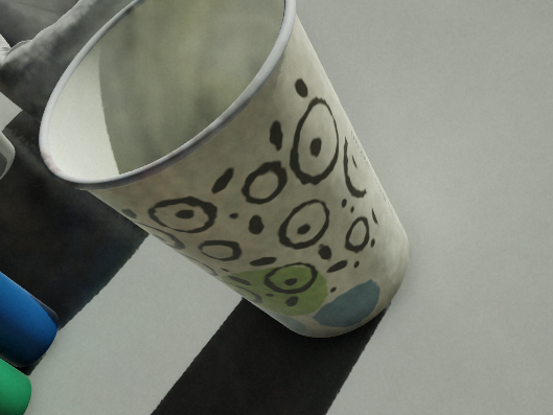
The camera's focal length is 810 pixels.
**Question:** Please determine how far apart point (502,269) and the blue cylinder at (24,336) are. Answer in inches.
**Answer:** They're about 8.2 inches apart.

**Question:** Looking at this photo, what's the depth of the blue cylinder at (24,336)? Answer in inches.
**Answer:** 14.1 inches.

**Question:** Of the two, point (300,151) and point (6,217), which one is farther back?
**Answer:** That's point (6,217).

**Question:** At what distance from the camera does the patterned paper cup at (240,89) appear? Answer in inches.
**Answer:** Estimated at 11.4 inches.

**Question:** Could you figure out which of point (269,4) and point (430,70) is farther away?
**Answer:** Point (430,70) sits farther back.

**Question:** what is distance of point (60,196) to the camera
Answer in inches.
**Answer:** Somewhere near 17.4 inches.

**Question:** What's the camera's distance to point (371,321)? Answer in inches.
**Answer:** The depth is 11.3 inches.

